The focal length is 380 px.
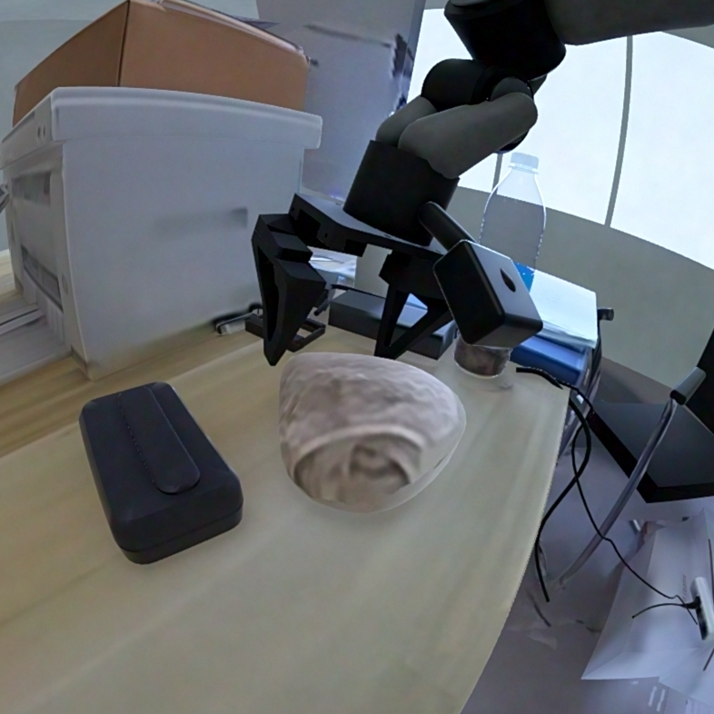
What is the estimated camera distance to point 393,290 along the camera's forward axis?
0.934ft

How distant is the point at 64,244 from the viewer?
0.226 m

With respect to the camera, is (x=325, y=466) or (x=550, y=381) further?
(x=550, y=381)

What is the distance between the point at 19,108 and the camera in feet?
0.952

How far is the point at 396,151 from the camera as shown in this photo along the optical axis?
0.177 metres

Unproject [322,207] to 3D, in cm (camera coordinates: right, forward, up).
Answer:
(-1.8, 19.5, 8.1)

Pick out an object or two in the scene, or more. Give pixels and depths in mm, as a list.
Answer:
- larger black case (144, 454): 167 mm
- white printer (160, 212): 277 mm

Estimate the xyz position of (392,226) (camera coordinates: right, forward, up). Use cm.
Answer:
(1.9, 19.4, 6.9)

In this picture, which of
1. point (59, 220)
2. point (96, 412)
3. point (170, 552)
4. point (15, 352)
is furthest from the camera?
point (15, 352)

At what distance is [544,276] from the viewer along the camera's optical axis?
2.194 feet

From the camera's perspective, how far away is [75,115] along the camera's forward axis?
0.178m

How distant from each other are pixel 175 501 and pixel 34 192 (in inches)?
13.37

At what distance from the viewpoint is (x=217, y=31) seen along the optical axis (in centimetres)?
25.3

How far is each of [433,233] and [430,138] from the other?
5.0cm

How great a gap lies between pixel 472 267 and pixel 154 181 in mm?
262

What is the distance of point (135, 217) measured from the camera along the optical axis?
25.9 centimetres

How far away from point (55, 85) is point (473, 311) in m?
0.455

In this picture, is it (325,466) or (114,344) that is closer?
(325,466)
